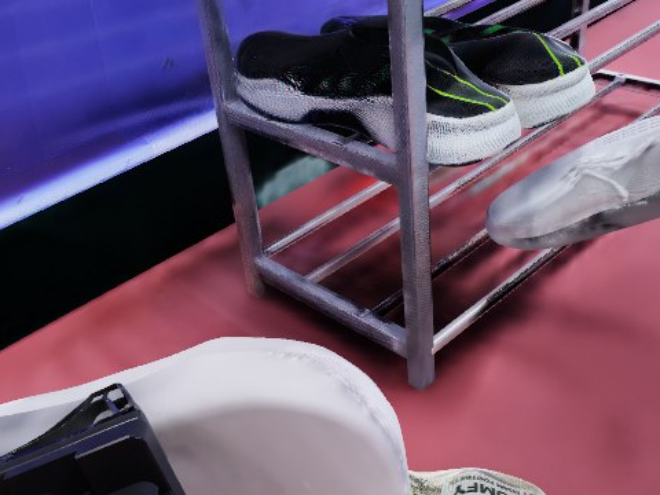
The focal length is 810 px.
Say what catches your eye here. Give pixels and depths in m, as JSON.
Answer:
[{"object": "white sneaker", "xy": [582, 193], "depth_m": 0.589}, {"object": "grey shoe rack", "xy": [398, 171], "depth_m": 0.552}]

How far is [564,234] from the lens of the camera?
0.608 metres

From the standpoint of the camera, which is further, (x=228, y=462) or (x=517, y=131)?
(x=517, y=131)

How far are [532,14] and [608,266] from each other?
0.540 metres

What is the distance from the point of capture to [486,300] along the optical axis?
26.96 inches

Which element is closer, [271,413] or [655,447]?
[271,413]

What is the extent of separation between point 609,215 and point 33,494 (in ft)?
1.511

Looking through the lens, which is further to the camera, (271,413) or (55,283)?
(55,283)

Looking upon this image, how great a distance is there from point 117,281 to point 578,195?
1.509 ft

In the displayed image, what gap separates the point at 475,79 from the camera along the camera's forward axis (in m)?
0.578

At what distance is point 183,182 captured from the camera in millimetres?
830

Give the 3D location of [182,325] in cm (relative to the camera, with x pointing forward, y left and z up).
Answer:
(75.4, 13.9, -7.3)

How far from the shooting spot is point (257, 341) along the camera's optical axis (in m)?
0.296

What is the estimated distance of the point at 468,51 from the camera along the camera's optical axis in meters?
0.614

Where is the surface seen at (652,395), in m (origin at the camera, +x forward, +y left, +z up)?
(0.631, -0.248, -0.114)

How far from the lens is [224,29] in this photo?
2.108 feet

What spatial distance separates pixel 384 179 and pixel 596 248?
1.061 feet

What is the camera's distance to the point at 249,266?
0.763 m
